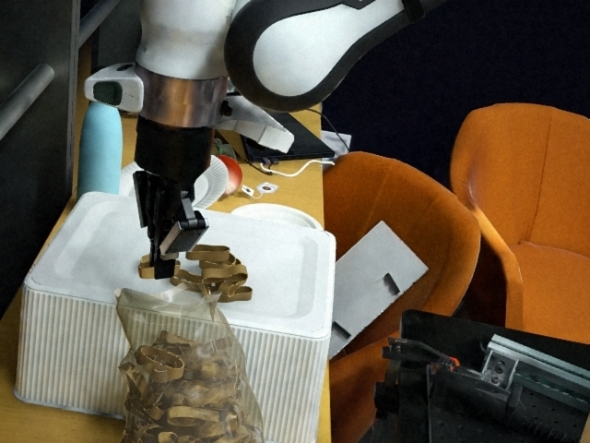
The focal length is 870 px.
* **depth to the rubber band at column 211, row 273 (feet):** 3
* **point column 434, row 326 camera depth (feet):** 4
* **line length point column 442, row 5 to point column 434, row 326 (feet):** 5
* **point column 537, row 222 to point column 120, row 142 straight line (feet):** 4
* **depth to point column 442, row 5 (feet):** 9
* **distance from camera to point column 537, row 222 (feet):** 8
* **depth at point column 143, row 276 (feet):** 3
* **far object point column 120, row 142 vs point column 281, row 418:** point column 120, row 142
